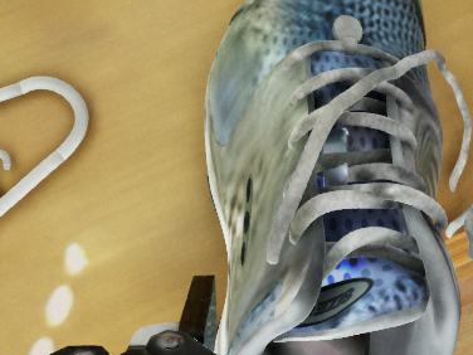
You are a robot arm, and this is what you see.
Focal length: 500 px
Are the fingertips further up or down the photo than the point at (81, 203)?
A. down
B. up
A
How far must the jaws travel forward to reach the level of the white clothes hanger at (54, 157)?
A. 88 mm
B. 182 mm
A
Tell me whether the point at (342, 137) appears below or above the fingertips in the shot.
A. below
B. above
B
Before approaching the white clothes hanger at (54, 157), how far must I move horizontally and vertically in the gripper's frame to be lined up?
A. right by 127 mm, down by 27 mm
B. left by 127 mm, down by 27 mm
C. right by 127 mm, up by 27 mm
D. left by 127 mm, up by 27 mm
D
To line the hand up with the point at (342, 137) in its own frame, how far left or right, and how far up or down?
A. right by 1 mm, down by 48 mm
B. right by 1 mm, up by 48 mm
B
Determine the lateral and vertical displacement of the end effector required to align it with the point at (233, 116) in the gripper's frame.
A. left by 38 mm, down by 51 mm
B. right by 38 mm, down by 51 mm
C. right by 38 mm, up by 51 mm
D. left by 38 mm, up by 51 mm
D
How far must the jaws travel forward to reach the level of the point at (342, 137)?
19 mm
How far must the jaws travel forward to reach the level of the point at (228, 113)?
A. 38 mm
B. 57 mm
B
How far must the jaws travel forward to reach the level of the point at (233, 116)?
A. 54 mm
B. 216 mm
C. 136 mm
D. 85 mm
A
